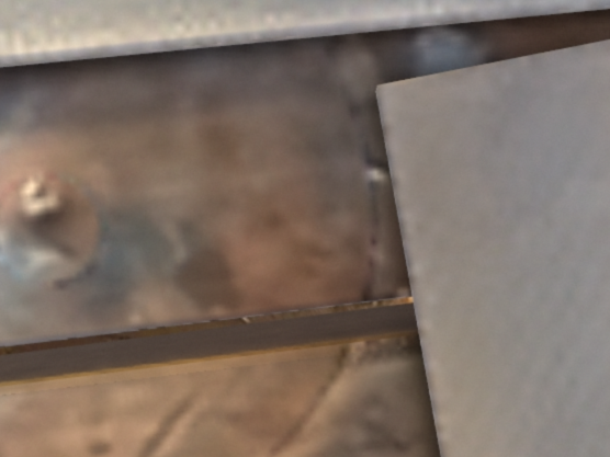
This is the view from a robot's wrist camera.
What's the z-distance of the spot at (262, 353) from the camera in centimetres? about 11.5 centimeters
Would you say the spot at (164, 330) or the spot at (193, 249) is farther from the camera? the spot at (164, 330)
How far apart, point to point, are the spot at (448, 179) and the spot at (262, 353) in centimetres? about 3.8 centimeters
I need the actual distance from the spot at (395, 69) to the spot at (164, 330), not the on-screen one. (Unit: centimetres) about 76.7 centimeters
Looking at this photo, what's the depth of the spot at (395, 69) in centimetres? about 10.7 centimeters
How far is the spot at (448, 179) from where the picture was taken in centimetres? about 10.5 centimeters
